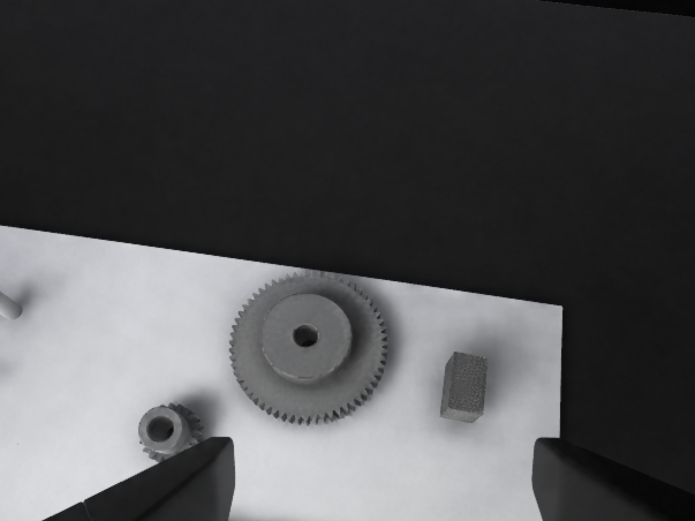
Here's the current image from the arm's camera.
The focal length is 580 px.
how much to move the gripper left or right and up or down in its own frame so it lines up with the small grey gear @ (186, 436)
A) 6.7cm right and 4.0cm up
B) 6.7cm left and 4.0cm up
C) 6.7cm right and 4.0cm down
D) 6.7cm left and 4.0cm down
D
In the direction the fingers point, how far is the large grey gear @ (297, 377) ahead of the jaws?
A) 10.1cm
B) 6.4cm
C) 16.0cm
A
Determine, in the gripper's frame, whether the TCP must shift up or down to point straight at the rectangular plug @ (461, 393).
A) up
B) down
B
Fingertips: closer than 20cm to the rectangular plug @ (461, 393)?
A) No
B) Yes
B
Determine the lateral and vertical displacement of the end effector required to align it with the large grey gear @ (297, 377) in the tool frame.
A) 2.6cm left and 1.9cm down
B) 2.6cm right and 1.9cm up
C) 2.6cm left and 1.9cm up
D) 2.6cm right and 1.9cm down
A
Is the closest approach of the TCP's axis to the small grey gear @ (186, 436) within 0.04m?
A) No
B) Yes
A
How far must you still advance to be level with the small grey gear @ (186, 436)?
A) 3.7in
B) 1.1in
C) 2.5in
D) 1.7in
A
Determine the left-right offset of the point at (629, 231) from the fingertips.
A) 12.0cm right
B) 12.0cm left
A
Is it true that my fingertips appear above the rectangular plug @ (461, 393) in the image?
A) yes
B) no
B
